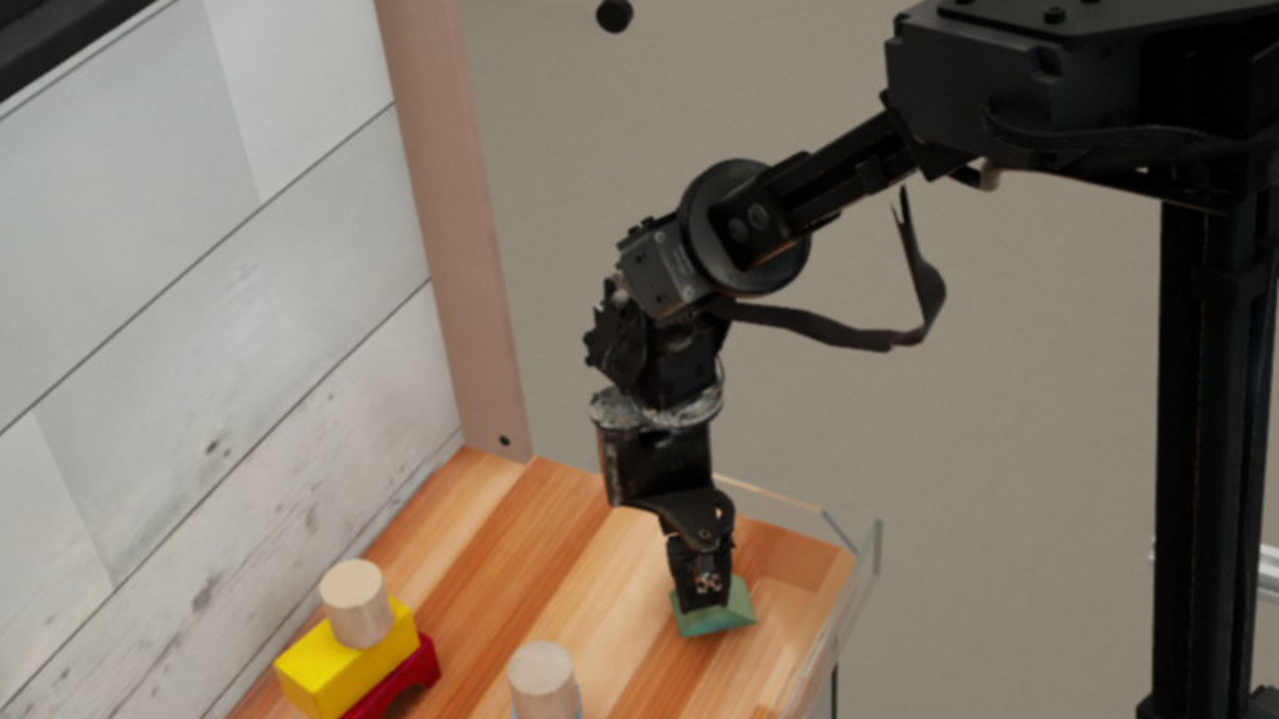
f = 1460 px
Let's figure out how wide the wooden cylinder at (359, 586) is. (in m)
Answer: 0.028 m.
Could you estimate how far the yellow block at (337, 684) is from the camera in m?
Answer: 0.656 m.
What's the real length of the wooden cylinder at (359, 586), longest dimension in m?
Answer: 0.040 m.
